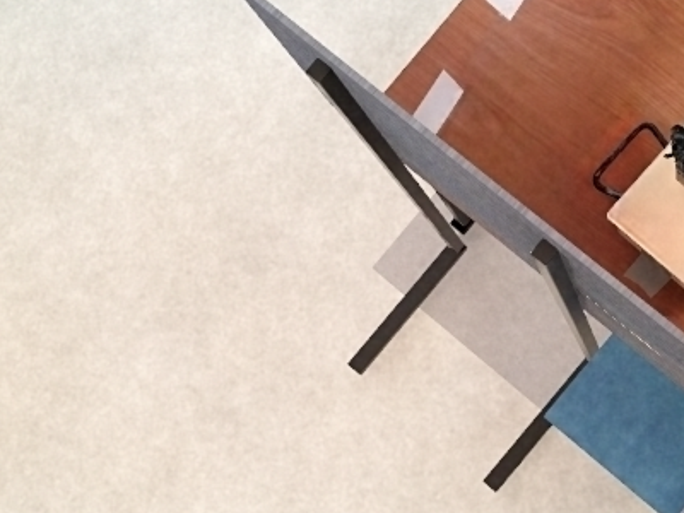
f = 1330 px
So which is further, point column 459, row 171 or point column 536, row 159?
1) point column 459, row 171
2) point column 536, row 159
2
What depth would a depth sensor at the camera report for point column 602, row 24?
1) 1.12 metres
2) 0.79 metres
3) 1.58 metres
3
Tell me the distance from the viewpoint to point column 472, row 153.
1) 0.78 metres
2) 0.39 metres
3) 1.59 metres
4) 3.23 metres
3
